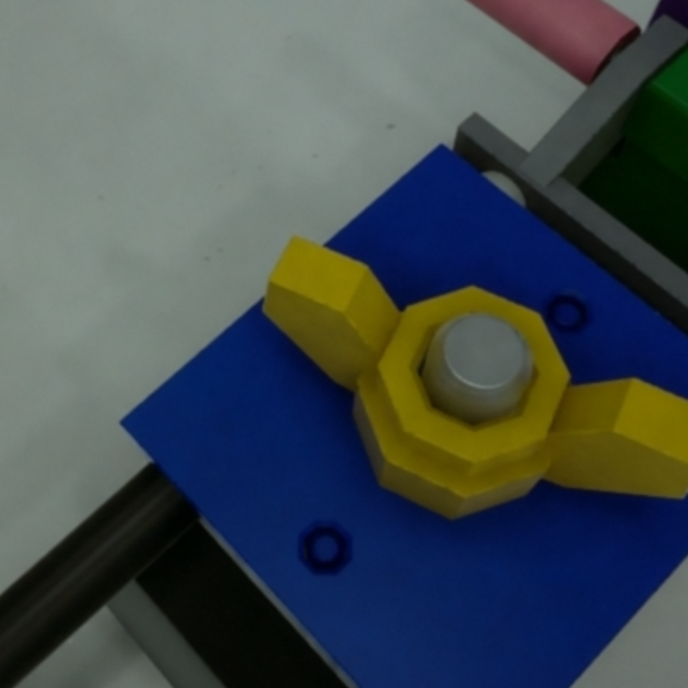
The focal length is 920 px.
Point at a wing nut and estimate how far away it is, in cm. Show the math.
Pixel: (387, 387)
Endpoints: (262, 305), (660, 496)
Size in pixels = sqrt((660 - 262)^2 + (496 - 305)^2) = 441 px
True size ≈ 6.9 cm
Depth = focal length * true size / size in pixels = 920 * 6.9 / 441 = 14.4 cm
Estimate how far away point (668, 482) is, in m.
0.136
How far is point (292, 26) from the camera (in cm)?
33.5
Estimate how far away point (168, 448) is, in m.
0.172
